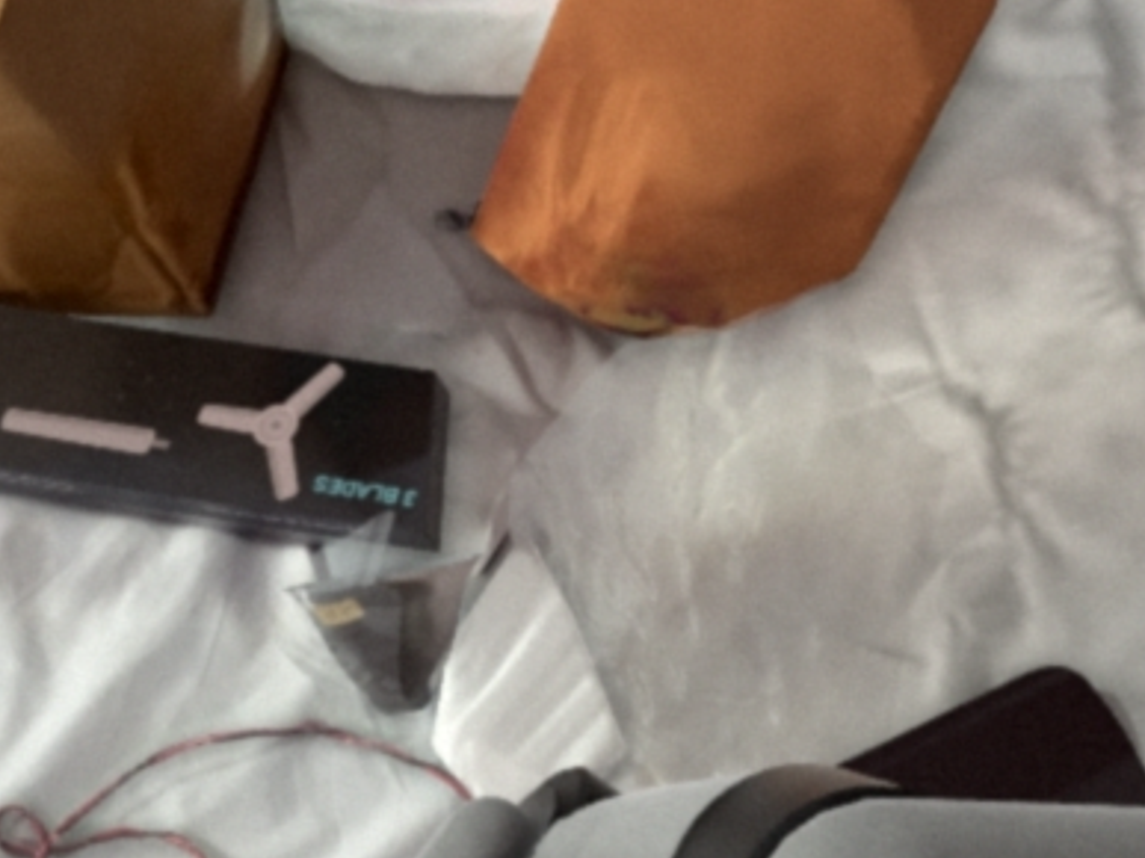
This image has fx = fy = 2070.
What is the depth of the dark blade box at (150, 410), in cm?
149.4
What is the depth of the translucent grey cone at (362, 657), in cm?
132.3
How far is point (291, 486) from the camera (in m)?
1.381
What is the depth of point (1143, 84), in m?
1.474
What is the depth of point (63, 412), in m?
1.442
